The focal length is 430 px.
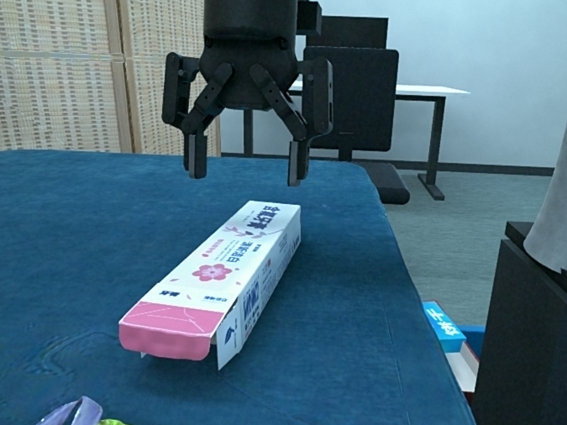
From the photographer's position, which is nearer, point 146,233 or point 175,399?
point 175,399

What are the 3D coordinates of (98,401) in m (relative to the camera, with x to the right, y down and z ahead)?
(-0.101, 0.103, 0.250)

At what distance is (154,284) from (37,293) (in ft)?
0.29

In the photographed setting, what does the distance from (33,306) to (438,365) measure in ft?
0.97

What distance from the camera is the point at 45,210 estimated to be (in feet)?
1.79

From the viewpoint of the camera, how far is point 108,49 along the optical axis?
1108 millimetres

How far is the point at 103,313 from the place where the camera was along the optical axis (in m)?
0.33

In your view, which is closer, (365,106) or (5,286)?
(5,286)

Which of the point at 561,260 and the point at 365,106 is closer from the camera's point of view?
the point at 561,260

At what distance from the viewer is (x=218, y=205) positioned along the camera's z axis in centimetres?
57.4

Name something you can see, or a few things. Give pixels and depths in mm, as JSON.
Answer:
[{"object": "toothpaste box", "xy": [206, 314], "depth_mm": 258}]

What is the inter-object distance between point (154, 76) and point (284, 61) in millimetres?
1022

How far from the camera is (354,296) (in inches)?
14.05

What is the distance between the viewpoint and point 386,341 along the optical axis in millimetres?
299

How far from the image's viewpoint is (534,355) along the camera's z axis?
0.40m

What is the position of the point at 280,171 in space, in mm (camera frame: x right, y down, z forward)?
(-5, -71, 753)

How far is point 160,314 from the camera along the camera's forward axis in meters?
0.26

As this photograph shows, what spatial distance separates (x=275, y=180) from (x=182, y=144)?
2.692 feet
